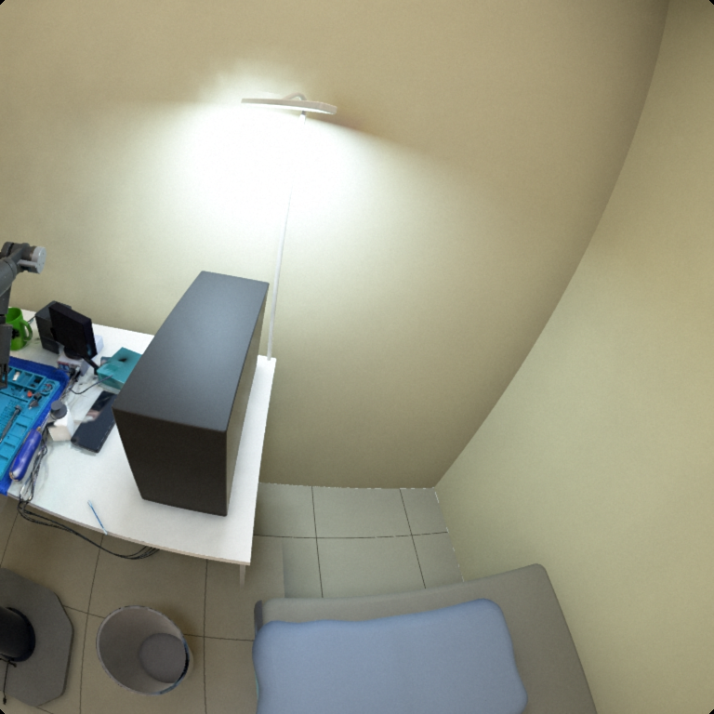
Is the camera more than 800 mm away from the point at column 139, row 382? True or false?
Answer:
false
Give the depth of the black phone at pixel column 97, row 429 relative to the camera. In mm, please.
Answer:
573
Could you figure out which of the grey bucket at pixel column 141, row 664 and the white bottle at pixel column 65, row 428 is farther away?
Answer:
grey bucket
